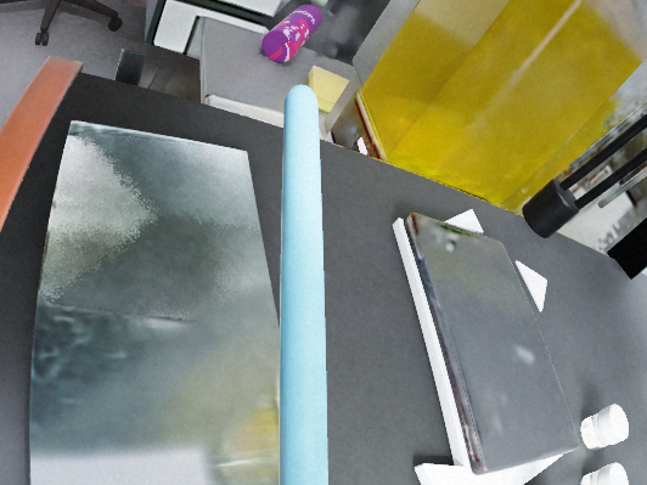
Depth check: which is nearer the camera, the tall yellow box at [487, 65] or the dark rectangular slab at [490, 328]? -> the dark rectangular slab
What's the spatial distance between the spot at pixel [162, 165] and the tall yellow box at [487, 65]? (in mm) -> approximately 274 mm
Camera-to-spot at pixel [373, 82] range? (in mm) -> approximately 465 mm
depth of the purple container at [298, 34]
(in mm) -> approximately 752 mm
